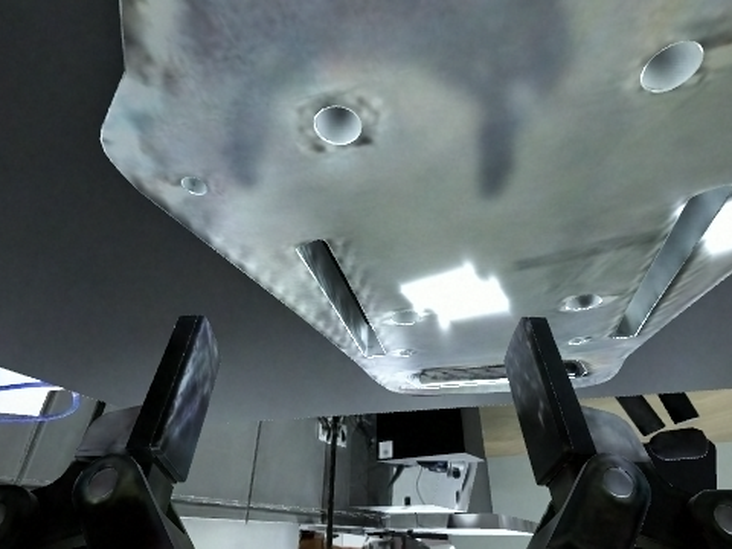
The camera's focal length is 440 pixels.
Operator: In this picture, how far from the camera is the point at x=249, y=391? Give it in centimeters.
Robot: 34.0 cm from the camera.
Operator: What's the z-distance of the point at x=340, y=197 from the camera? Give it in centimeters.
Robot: Around 12.0 cm.
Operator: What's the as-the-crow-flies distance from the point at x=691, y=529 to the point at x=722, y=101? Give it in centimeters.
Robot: 8.6 cm or so.
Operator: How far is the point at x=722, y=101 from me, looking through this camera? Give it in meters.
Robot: 0.092 m, roughly.
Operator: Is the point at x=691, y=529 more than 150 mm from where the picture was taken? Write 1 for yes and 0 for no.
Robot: 0
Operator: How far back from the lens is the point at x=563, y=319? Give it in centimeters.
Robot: That's 18.1 cm.
